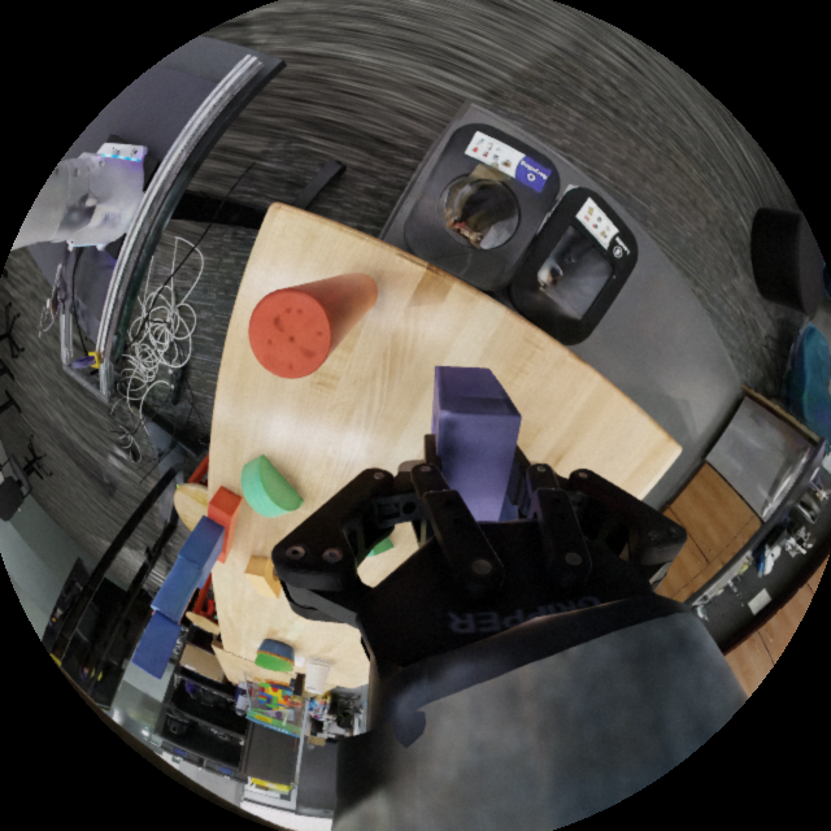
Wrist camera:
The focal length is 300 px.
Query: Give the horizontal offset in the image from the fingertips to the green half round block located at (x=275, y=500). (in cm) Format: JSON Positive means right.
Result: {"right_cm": -18.7}
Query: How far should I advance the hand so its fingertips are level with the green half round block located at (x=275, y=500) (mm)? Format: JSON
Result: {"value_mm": 105}
